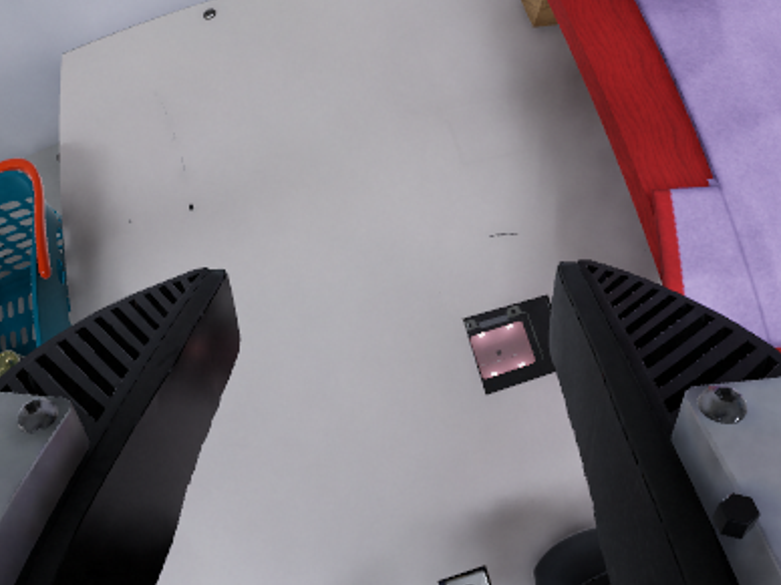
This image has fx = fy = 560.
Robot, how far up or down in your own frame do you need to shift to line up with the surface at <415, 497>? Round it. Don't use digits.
Down by twenty-six centimetres.
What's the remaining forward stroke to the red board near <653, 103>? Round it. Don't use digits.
Twenty-seven centimetres.
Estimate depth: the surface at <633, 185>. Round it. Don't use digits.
Thirty-six centimetres.
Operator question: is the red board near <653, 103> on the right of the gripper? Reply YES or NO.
YES.
